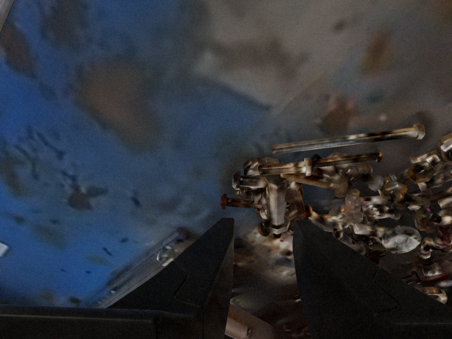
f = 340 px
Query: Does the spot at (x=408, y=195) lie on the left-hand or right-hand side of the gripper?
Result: Right.
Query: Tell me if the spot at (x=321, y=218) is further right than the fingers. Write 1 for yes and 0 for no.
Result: 1
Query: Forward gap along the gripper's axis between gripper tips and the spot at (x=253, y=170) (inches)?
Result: 0.3 inches.
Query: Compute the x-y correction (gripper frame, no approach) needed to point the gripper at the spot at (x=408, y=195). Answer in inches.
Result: 1.9 inches to the right and 0.4 inches up.
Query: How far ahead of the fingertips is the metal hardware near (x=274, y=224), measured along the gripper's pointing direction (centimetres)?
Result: 1.1 centimetres.
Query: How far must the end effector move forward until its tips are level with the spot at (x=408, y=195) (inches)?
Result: 0.4 inches.
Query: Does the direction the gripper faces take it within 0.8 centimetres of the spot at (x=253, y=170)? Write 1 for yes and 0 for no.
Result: 0
